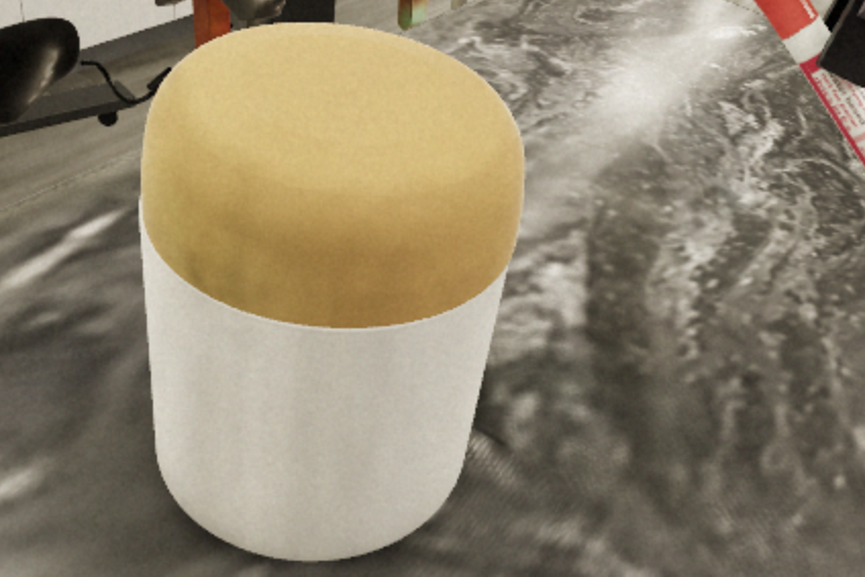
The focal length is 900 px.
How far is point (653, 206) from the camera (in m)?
0.401
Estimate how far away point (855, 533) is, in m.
0.278
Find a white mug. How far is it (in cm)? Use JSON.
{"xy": [290, 345], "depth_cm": 18.4}
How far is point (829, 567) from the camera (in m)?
0.266
